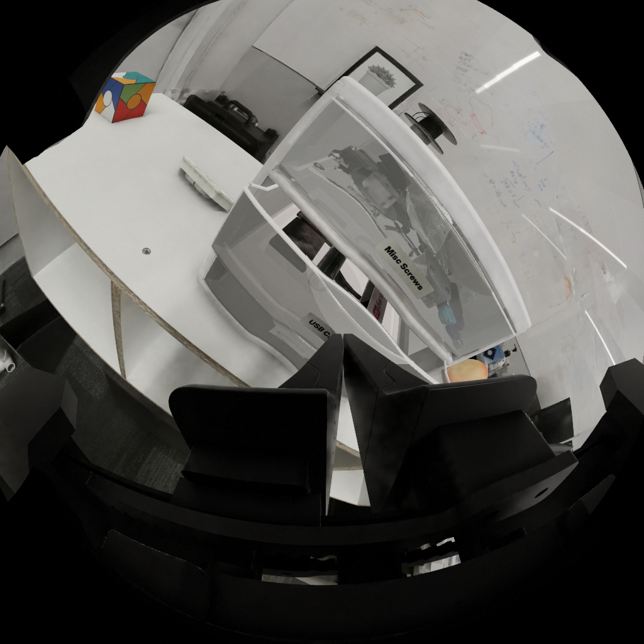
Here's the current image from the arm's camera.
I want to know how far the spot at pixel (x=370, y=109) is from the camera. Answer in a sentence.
The image puts the spot at pixel (x=370, y=109) at a depth of 76 mm.

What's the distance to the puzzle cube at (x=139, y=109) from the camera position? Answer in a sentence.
From where the picture was taken, the puzzle cube at (x=139, y=109) is about 183 mm away.

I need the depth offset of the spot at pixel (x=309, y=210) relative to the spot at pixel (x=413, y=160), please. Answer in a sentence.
In this image, the spot at pixel (x=309, y=210) is behind the spot at pixel (x=413, y=160) by roughly 32 mm.

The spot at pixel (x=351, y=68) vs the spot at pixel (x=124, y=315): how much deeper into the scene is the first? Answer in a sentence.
Behind the spot at pixel (x=124, y=315), at a greater camera distance, sits the spot at pixel (x=351, y=68), by 465 mm.

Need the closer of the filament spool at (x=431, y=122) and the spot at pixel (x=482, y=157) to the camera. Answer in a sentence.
From the camera's viewpoint, the closer of the filament spool at (x=431, y=122) and the spot at pixel (x=482, y=157) is the filament spool at (x=431, y=122).

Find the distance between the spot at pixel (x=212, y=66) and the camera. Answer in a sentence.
The spot at pixel (x=212, y=66) lies at roughly 620 mm from the camera.

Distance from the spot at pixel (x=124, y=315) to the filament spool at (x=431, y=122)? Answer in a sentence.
The Euclidean distance from the filament spool at (x=431, y=122) to the spot at pixel (x=124, y=315) measures 945 mm.

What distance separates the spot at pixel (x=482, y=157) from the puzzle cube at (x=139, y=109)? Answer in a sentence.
The distance from the spot at pixel (x=482, y=157) to the puzzle cube at (x=139, y=109) is 1175 mm.

